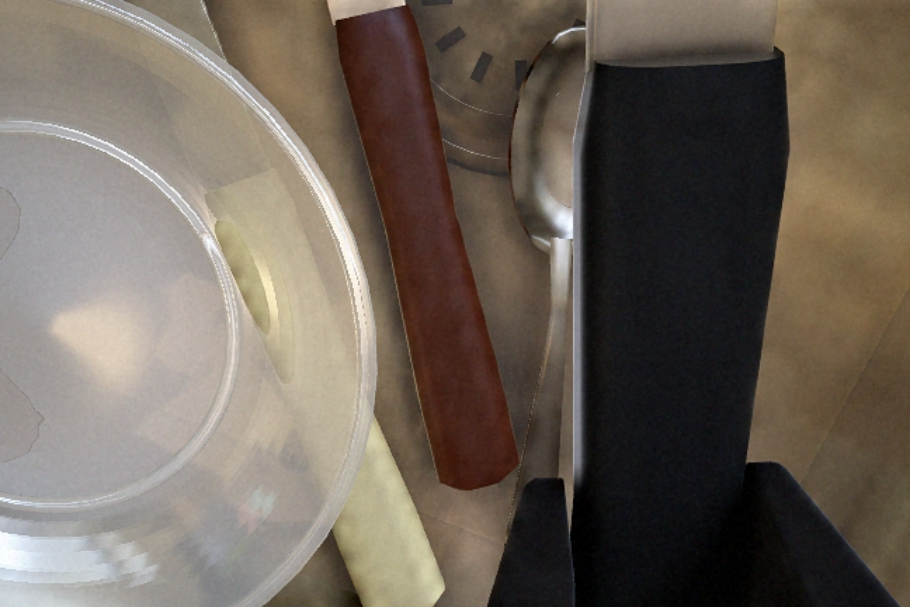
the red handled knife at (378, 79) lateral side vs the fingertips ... Left
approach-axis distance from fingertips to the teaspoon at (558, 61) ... 0.133 m
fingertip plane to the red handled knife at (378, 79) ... 0.123 m
